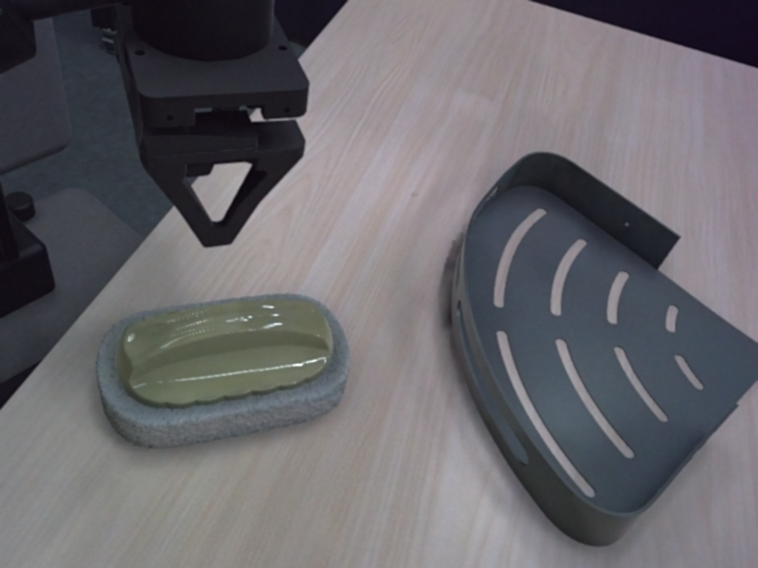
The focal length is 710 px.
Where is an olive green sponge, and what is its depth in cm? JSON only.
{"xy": [271, 366], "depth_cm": 37.7}
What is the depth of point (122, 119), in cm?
157.4
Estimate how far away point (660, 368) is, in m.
0.460
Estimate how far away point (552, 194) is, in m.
0.570
